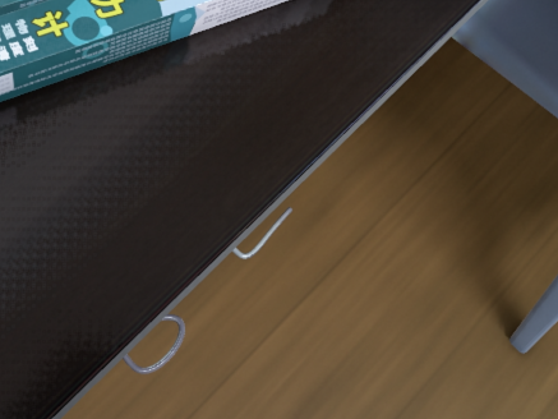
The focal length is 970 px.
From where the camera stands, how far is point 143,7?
0.489 meters

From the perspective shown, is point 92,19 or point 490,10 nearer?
point 92,19

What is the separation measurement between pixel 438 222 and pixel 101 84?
0.909m

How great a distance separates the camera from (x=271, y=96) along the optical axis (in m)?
0.522

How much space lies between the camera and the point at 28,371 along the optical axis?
1.451 feet

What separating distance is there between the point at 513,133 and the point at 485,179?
0.093m

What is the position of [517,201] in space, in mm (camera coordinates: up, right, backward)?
(12, 339, -1391)

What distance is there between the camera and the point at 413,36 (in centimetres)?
55.6

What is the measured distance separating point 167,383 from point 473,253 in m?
0.460

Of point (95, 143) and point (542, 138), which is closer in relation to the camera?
point (95, 143)

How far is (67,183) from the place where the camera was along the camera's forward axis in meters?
0.479

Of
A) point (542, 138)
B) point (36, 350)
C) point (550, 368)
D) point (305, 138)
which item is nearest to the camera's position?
point (36, 350)

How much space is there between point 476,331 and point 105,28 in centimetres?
93.1

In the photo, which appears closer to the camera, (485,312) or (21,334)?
(21,334)

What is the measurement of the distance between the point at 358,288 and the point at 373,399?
14.7 centimetres

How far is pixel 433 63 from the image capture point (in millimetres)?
1447

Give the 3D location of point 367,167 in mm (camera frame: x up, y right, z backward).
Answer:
(58, 123, -1359)

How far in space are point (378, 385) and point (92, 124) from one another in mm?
832

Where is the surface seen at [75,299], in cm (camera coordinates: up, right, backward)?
(-4.3, -9.7, -45.9)

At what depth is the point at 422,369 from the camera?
1268mm

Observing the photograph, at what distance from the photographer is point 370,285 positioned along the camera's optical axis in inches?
51.02

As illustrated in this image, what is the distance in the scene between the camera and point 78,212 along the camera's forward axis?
0.475 meters

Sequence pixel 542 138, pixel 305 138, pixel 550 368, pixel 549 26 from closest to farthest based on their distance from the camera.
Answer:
pixel 305 138, pixel 549 26, pixel 550 368, pixel 542 138
